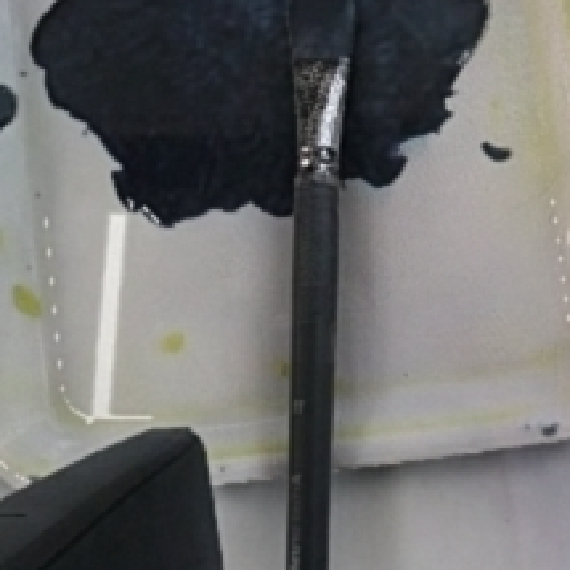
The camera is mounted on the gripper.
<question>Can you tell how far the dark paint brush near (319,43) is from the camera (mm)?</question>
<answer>218</answer>
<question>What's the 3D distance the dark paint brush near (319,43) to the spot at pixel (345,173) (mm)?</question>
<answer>39</answer>
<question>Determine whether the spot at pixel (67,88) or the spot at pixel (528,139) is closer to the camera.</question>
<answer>spot at pixel (528,139)</answer>
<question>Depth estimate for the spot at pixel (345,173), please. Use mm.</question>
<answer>218</answer>
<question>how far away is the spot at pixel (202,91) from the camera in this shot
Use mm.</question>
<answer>234</answer>
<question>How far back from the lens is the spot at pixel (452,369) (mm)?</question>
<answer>202</answer>
